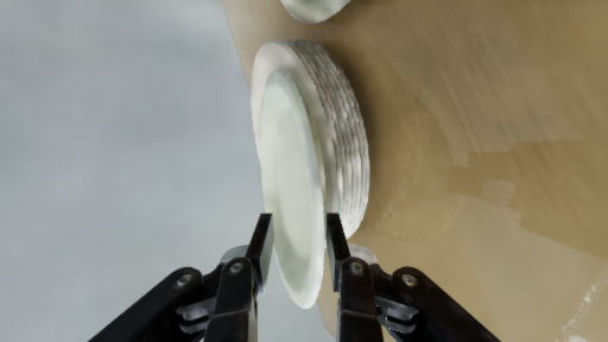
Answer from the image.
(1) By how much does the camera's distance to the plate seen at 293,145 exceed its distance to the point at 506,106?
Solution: 11.1 centimetres
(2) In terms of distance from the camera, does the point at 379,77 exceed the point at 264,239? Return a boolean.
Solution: true
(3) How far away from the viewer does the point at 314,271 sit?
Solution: 12.8 centimetres
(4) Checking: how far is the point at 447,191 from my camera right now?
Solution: 11.8 centimetres
